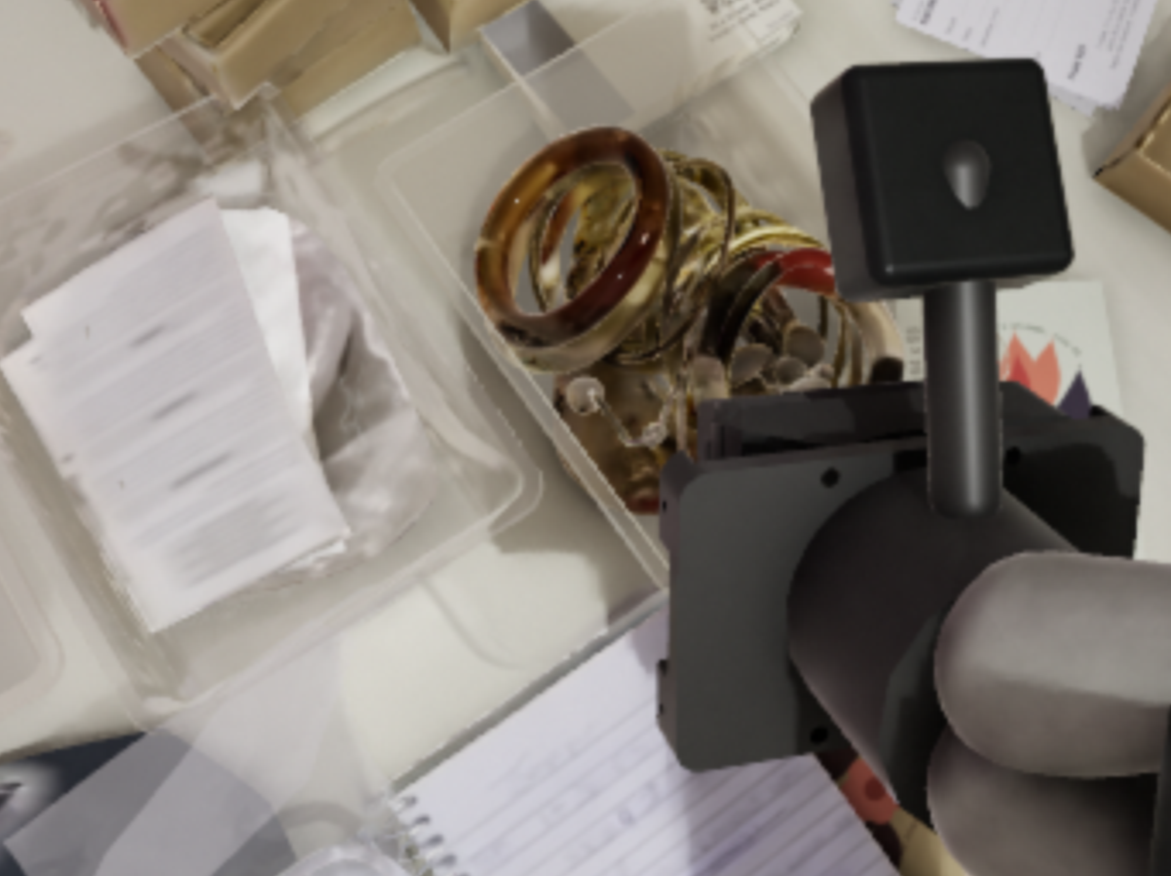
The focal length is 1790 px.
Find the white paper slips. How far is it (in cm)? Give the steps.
Position in the image: (190, 438)
Edges: (96, 261), (257, 583)
Apparent span = sqrt((257 - 96)^2 + (583 - 261)^2) = 360 px
Actual span: about 10.4 cm
Distance from the camera = focal length * actual span / apparent span = 1790 * 10.4 / 360 = 51.7 cm
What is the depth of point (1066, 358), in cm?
55.1
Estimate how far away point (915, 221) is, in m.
0.32
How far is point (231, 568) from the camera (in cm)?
48.1
